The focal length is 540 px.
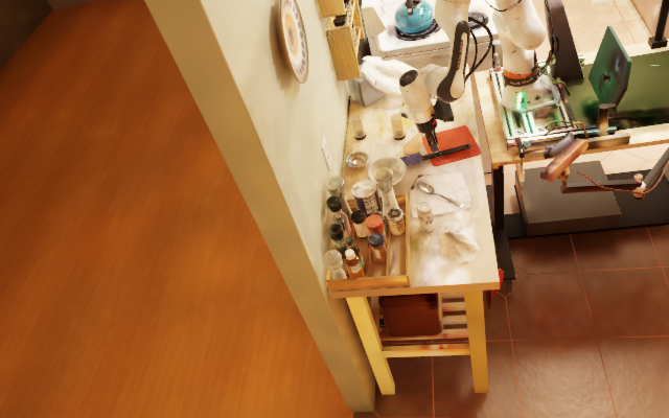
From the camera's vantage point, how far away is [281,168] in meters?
1.427

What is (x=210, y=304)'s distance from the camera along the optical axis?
119.52 inches

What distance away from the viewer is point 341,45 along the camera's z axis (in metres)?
2.127

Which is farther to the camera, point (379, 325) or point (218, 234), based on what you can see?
point (218, 234)

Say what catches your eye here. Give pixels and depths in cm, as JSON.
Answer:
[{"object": "red silicone trivet", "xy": [447, 142], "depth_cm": 212.4}, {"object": "blue kettle", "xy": [405, 20], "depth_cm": 267.2}, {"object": "white paper", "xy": [453, 189], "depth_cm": 194.9}, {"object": "crumpled tissue", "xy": [458, 247], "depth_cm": 173.8}, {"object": "black handled spatula", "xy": [415, 160], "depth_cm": 208.6}, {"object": "wooden spice shelf", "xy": [344, 65], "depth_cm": 219.2}]

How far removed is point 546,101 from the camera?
216.2 cm

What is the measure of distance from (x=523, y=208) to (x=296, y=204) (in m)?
1.667

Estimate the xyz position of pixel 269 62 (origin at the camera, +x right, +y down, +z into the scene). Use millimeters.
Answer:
(-168, -378, 1401)

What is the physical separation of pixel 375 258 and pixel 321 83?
66.3cm

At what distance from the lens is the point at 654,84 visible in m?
2.141

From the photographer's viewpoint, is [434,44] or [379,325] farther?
[434,44]

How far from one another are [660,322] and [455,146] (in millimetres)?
1248

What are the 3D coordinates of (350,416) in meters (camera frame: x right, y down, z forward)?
(0.072, 0.923, 2.419)

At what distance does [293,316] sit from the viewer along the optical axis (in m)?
2.856

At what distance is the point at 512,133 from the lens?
2104 millimetres

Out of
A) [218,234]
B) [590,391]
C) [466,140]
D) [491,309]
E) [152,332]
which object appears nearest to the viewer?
[466,140]

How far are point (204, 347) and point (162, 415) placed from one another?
38.0 cm

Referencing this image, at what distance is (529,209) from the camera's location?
9.018 ft
